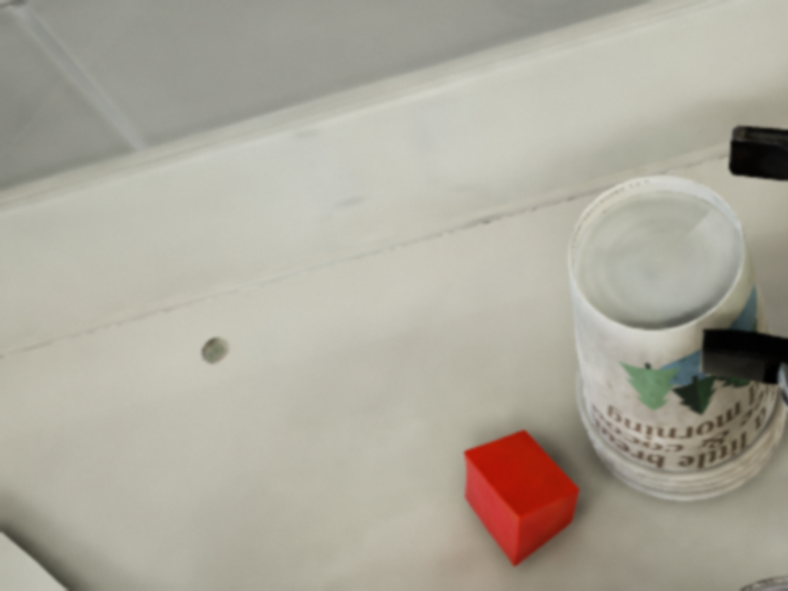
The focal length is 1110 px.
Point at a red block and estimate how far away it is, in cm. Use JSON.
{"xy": [517, 486], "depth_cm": 46.2}
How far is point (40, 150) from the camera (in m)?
0.48
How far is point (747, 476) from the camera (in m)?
0.47
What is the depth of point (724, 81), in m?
0.52
